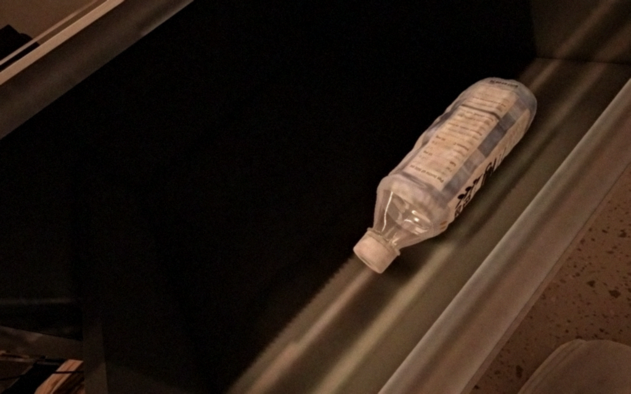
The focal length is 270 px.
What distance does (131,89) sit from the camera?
2.043 feet

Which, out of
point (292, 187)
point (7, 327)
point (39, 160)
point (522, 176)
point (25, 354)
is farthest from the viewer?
point (25, 354)

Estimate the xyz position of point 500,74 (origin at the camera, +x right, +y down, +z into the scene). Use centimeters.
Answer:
(22.2, -14.7, 32.5)

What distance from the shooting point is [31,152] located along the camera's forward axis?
1.290 ft

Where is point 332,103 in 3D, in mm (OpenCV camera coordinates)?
(27, -150, 433)

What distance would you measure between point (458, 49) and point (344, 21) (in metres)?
0.225

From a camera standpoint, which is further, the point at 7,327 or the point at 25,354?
the point at 25,354

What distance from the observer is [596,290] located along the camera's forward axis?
0.658m

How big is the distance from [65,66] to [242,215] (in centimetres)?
24.4

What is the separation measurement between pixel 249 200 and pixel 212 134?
0.777 feet

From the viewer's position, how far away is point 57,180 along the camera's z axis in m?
0.391

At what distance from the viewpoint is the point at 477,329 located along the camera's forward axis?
0.316ft

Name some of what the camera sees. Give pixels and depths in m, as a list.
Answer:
- plastic bottle [506, 107]: 0.219 m

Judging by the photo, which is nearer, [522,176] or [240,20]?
[522,176]

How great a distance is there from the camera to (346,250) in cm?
26.8

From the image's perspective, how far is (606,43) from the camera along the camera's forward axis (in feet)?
0.876

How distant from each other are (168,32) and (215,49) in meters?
0.109

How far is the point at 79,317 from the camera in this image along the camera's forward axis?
9.23 inches
